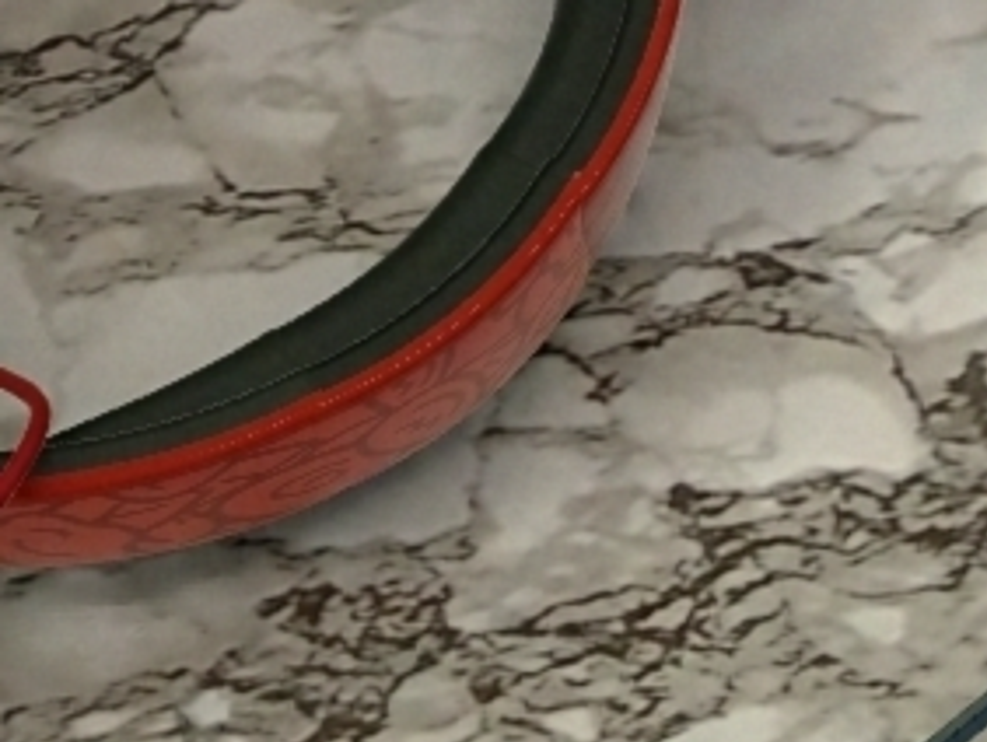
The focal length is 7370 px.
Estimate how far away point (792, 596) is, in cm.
96.5
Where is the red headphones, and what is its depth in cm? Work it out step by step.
Location: (393, 327)
Edges: (99, 563), (671, 70)
Size in pixels = sqrt((671 - 99)**2 + (563 - 70)**2) = 755 px
True size ~ 9.7 cm
Depth = focal length * true size / size in pixels = 7370 * 9.7 / 755 = 94.7 cm
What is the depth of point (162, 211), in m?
0.986
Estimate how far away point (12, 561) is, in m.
0.951
